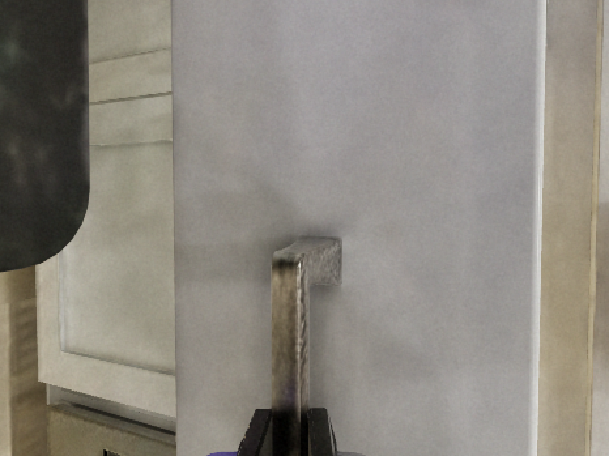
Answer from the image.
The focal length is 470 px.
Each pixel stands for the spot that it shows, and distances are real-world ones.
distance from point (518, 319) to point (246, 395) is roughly 11.9 centimetres
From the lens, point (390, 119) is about 17.4 centimetres away.
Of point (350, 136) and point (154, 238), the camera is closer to point (350, 136).
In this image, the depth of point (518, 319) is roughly 15.9 centimetres.
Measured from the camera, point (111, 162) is 69.4 centimetres away.
